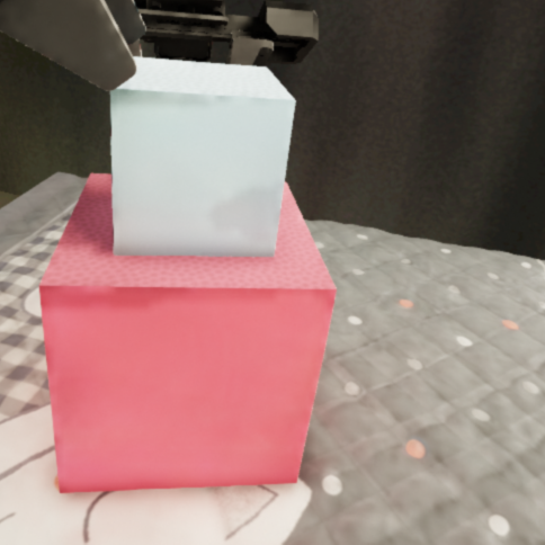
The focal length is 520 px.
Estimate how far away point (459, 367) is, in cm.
30.6
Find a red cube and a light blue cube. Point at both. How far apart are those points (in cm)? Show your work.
Red cube: pixel (213, 351), depth ≈ 18.7 cm
Light blue cube: pixel (222, 173), depth ≈ 17.9 cm
Difference in the image plane ≈ 6.3 cm
Depth difference = 18.7 - 17.9 = 0.8 cm
Straight-line distance = √(difference in the image plane² + depth difference²) = √(6.3² + 0.8²) = 6.4 cm
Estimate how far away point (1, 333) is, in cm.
29.5
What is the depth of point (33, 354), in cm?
28.2
